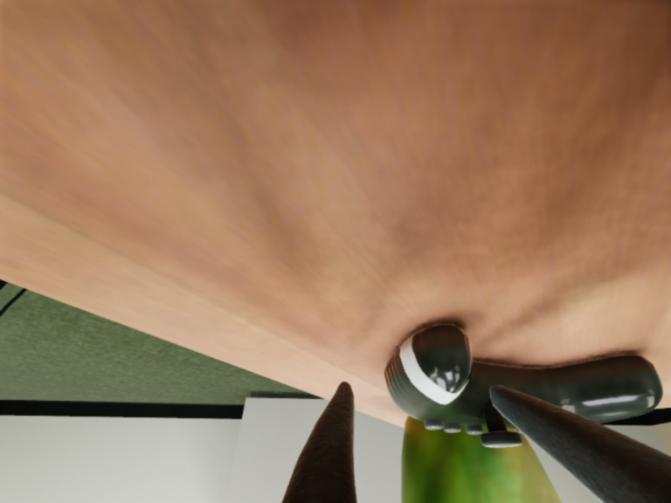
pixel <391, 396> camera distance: 168 millimetres.
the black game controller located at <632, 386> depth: 158 millimetres.
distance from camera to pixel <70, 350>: 1390 millimetres.
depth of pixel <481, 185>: 77 millimetres.
